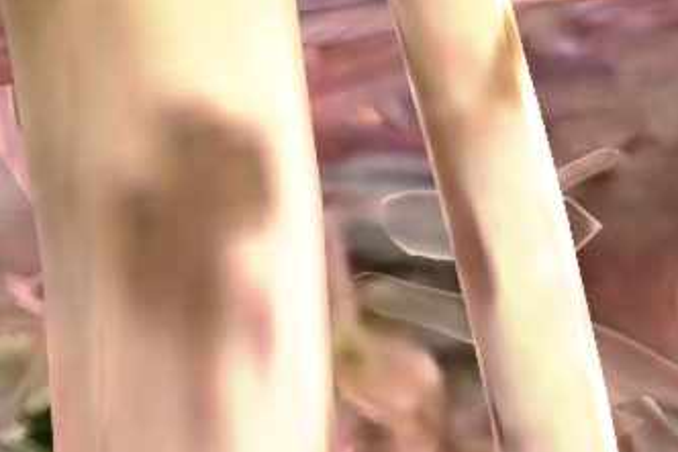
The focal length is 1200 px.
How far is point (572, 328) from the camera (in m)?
0.20
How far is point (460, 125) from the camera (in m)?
0.21
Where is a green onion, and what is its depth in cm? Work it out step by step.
Location: (507, 254)
Opposite edges: (433, 177), (549, 150)
Size in the image = √((549 - 433)² + (177 - 150)²) = 119 px
Actual size ≈ 2.0 cm
Distance = focal length · actual size / size in the image = 1200 · 2.0 / 119 = 20.2 cm
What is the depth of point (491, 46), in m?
0.21
